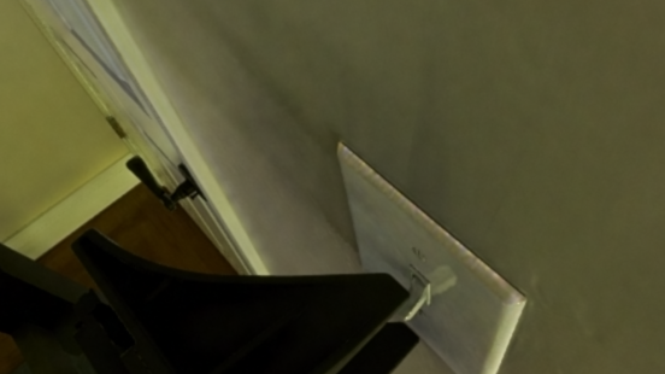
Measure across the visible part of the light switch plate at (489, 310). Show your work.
True span: about 8.0 cm
Edges: (345, 190), (505, 350)
Span in the image = sqrt((505 - 345)^2 + (350 - 190)^2) = 226 px
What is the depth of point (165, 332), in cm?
20.3
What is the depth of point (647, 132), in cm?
8.7
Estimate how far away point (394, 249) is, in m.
0.225
